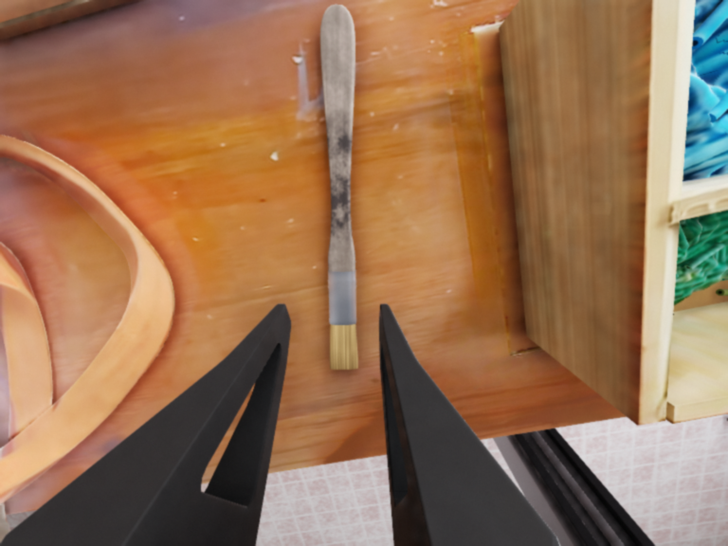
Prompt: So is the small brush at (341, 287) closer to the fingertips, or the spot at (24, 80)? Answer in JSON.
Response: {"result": "small brush at (341, 287)"}

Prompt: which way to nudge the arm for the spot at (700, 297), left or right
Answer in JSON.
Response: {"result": "right"}

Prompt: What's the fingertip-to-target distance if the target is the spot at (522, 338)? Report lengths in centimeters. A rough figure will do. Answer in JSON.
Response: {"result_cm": 10}

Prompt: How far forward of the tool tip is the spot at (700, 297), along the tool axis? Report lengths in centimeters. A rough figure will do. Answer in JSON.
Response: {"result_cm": 1}

